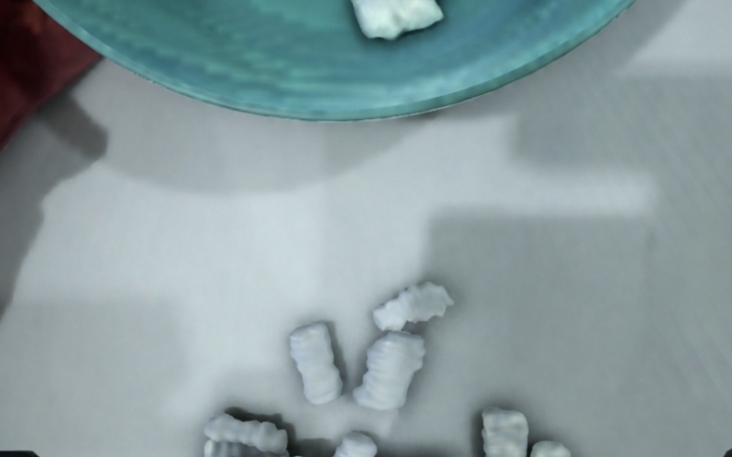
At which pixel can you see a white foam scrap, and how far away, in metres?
(391,6), 0.171 metres

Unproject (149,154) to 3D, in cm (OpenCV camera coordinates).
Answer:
(-6.6, -2.3, 19.2)

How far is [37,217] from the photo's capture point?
19.6 cm

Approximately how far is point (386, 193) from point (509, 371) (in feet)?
0.221

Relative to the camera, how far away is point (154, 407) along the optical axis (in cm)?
19.6

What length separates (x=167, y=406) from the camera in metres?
0.196

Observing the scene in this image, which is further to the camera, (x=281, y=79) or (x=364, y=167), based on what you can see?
(x=364, y=167)

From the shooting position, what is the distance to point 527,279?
18.6cm

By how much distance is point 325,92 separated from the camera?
0.526 ft

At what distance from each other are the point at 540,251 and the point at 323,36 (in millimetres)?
92

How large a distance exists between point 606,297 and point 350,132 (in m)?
0.094

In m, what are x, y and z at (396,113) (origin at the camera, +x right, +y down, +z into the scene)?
(0.006, -0.022, 0.118)

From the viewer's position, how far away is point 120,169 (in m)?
0.193

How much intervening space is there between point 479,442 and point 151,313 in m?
0.109

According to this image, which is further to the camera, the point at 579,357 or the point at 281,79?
the point at 579,357

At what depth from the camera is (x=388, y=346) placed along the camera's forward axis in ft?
0.596

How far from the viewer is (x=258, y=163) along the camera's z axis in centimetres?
19.0
